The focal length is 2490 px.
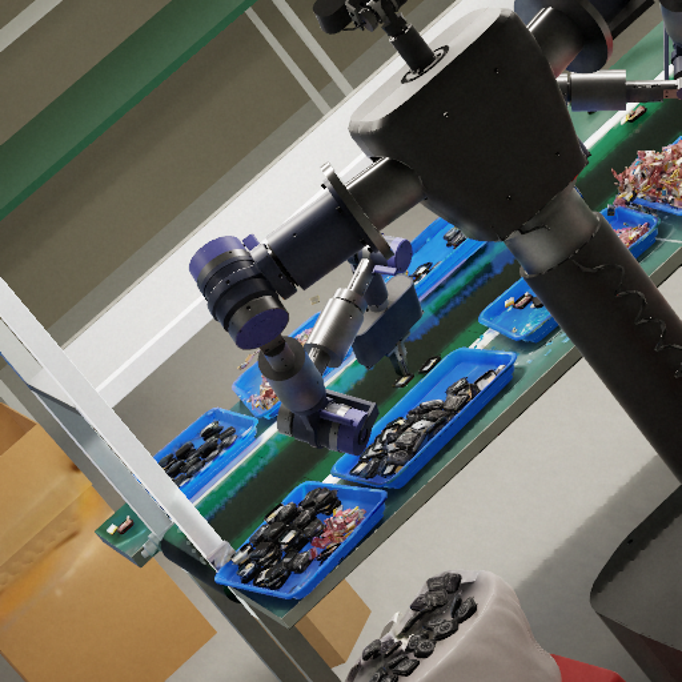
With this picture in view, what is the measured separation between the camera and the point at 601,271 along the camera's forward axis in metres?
3.835

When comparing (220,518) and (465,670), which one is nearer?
(465,670)

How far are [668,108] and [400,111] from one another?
132.6 cm

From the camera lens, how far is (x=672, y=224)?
4.377m

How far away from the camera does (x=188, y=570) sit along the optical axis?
4624 mm

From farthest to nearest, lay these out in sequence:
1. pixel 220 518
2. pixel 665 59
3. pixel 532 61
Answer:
pixel 220 518
pixel 665 59
pixel 532 61

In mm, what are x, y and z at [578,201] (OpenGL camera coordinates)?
(367, 215, -3844)

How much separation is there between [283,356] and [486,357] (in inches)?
24.65

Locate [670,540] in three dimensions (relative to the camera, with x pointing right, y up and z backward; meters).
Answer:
(0.556, -0.336, -4.198)

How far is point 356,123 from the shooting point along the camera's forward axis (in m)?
3.777

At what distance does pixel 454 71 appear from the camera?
145.69 inches

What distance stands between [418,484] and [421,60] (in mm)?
773

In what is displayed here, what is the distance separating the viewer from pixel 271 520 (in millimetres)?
4328

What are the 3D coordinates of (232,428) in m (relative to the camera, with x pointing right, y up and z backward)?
(-0.217, -0.174, -4.975)

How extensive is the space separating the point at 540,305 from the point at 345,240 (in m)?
0.746

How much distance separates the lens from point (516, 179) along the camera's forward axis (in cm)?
375.2

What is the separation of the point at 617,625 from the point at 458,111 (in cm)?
94.4

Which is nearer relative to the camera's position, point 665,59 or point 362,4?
point 362,4

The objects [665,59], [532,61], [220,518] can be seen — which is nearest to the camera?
[532,61]

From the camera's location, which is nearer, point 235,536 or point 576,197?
point 576,197

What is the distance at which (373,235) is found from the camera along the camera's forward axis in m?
3.718

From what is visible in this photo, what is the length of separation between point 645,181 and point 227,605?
46.22 inches

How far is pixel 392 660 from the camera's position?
391.3 cm
